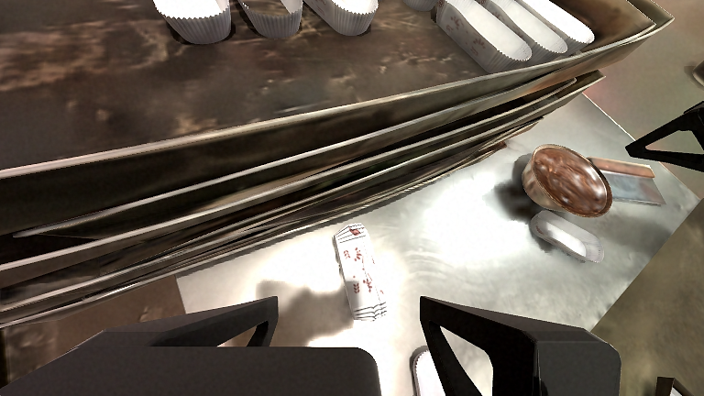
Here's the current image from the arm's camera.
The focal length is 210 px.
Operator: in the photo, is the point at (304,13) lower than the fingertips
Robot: No.
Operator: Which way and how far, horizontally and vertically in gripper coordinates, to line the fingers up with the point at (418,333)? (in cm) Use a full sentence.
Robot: In the end effector's frame, pointing the fingers straight at the point at (418,333) calls for a shift of 11.3 centimeters right and 17.6 centimeters down.
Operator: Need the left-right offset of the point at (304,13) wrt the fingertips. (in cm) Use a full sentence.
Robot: Seen from the wrist camera, the point at (304,13) is offset from the fingertips by 5.7 centimeters left.
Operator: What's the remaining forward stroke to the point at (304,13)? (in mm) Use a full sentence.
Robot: Ignoring sideways offset, the point at (304,13) is ahead of the fingertips along the gripper's pointing direction by 156 millimeters.
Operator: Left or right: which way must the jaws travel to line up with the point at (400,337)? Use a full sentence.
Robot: To bring the tool in line with the point at (400,337), nudge it right.
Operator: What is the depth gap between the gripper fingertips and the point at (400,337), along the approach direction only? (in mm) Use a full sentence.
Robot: The remaining forward travel before the fingers are even with the point at (400,337) is 221 millimeters.
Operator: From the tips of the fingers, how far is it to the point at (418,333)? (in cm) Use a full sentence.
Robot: The gap between the jaw tips and the point at (418,333) is about 31.0 centimeters.
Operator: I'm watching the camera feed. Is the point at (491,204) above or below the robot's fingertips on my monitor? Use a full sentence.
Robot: In the shot, the point at (491,204) is above the robot's fingertips.
